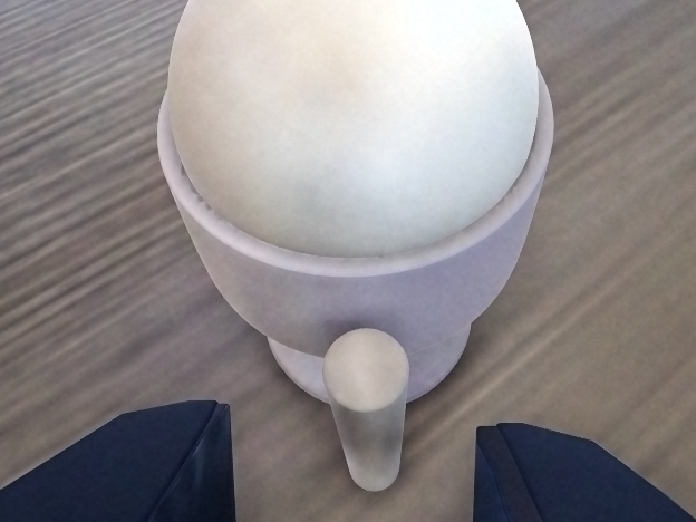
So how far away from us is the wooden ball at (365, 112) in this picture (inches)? About 1.9 in
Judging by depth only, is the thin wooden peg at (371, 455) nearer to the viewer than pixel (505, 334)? Yes
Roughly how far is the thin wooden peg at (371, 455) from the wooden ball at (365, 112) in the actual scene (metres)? About 0.046 m
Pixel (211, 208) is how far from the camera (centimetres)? About 6.2 cm
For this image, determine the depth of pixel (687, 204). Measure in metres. About 0.126 m
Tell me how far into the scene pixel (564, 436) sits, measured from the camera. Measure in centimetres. About 6.2 cm
